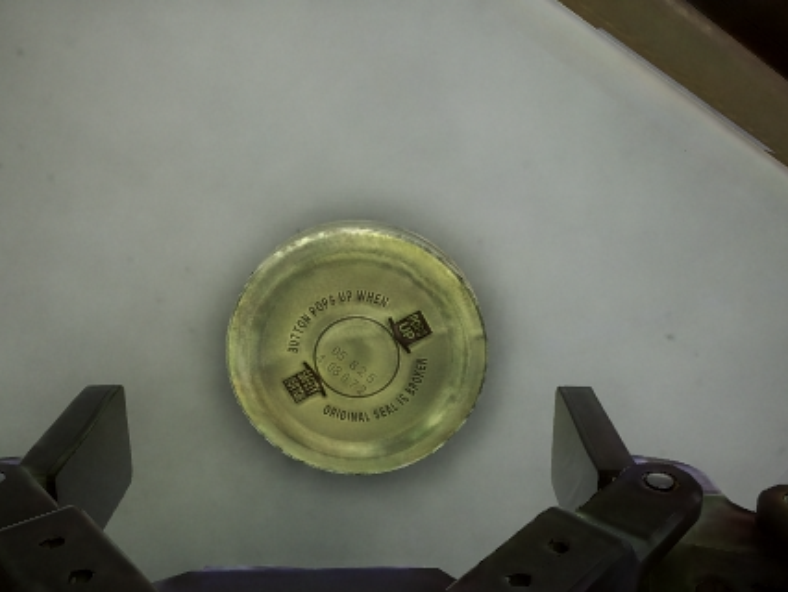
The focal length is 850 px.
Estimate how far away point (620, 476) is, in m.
0.125
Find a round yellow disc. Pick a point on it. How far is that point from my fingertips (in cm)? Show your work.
Where the fingertips would meet: at (345, 405), depth ≈ 18.3 cm
Round yellow disc: at (393, 387), depth ≈ 21.6 cm
Forward = object depth - fingertip depth = 21.6 - 18.3 = 3.3 cm
Right of the fingertips ≈ 1.0 cm
Down from the fingertips ≈ 0.0 cm
Distance = sqrt(forward^2 + right^2 + down^2) = sqrt(3.3^2 + 1.0^2 + 0.0^2) = 3.4 cm
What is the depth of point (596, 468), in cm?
13.3
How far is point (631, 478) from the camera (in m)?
0.125
